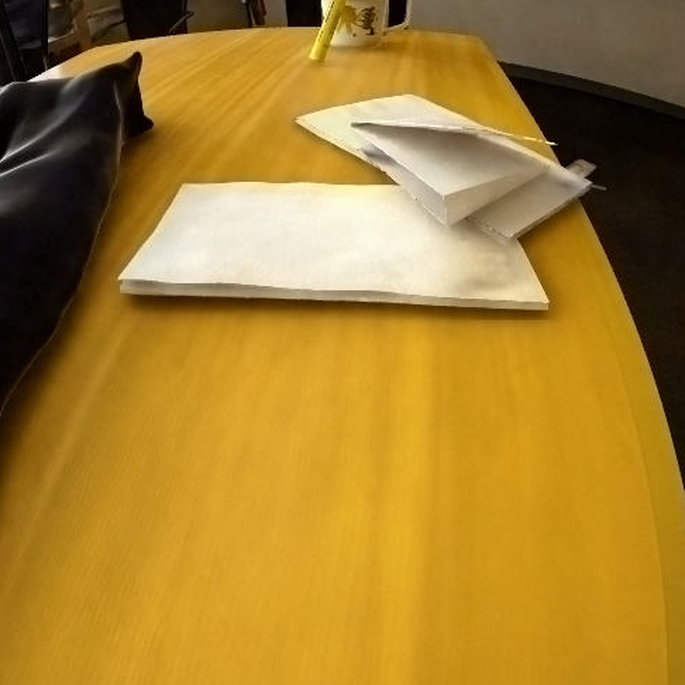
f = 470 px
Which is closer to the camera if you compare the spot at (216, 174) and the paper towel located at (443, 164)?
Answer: the paper towel located at (443, 164)
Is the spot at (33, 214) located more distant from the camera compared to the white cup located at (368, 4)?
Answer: no
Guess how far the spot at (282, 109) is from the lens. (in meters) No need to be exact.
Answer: 0.37 m
